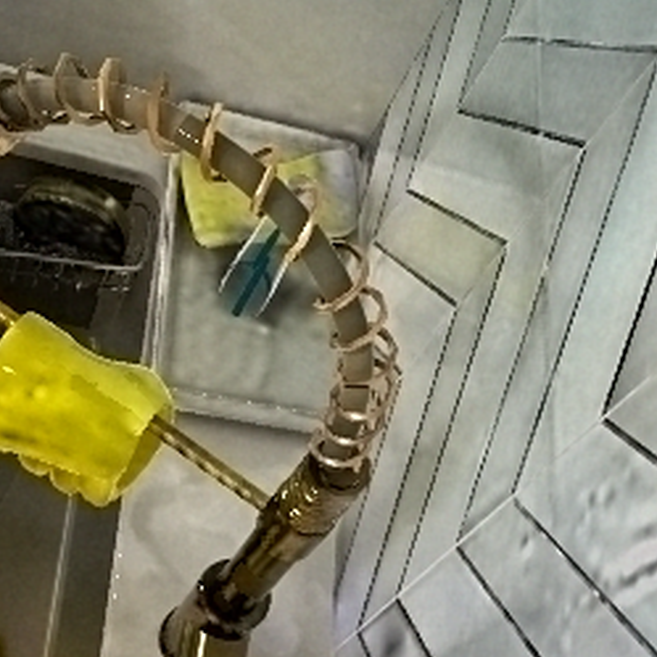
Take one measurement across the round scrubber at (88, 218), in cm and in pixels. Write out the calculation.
Real size: about 8.4 cm
Endpoints: (15, 208), (129, 224)
Apparent size = sqrt((129 - 15)^2 + (224 - 208)^2) = 115 px
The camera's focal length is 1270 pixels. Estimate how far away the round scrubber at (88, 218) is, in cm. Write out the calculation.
Depth = focal length * real size / apparent size = 1270 * 8.4 / 115 = 92.8 cm
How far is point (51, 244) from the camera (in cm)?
96.2
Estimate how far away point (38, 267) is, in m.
0.958
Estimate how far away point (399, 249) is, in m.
0.864
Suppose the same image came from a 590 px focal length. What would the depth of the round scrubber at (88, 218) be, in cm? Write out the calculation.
Depth = focal length * real size / apparent size = 590 * 8.4 / 115 = 43.1 cm
